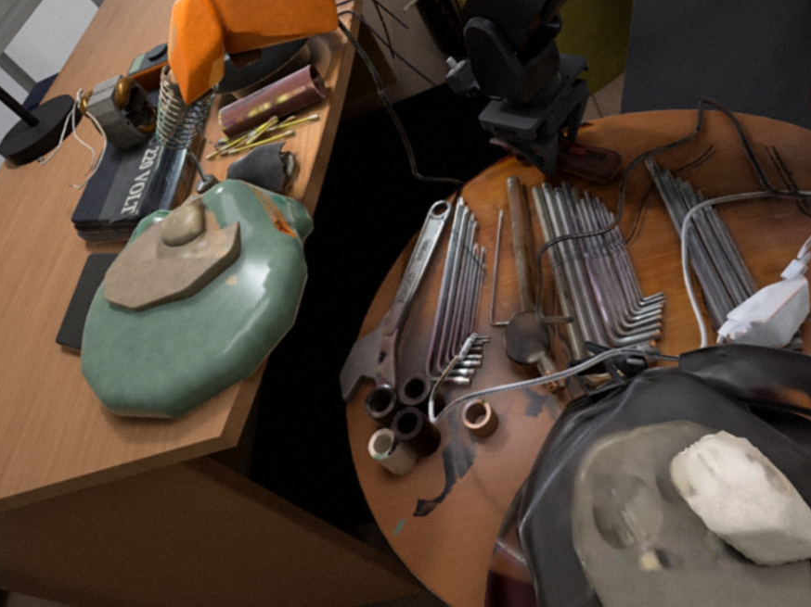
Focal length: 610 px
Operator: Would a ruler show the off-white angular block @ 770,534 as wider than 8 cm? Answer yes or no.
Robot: no
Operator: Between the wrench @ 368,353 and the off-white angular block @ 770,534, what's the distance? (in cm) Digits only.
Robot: 36.8
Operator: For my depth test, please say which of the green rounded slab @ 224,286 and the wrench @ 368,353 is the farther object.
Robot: wrench
